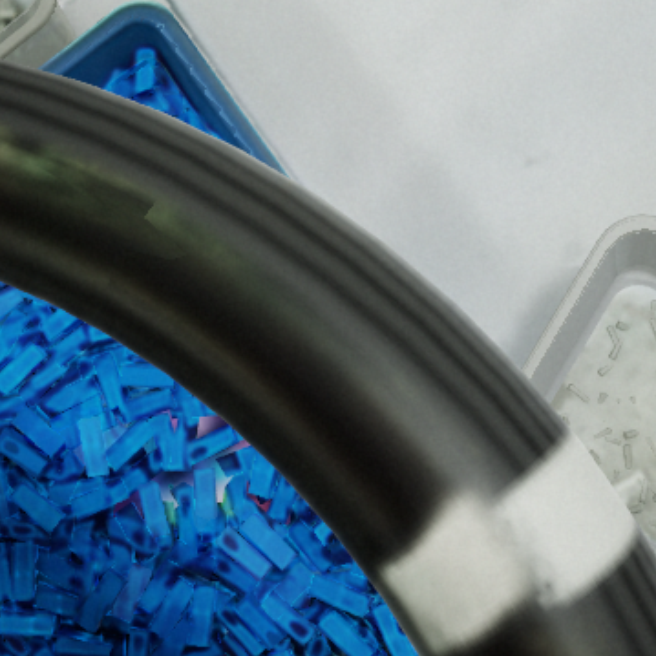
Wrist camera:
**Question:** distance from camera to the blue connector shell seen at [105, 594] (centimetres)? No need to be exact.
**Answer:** 49 centimetres

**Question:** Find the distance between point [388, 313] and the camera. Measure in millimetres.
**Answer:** 151 millimetres

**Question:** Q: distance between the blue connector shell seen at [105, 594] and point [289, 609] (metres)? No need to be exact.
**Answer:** 0.08 metres

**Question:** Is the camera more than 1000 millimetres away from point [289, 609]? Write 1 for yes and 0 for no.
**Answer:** 0

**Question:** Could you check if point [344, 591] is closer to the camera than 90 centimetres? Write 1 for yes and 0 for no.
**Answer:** 1

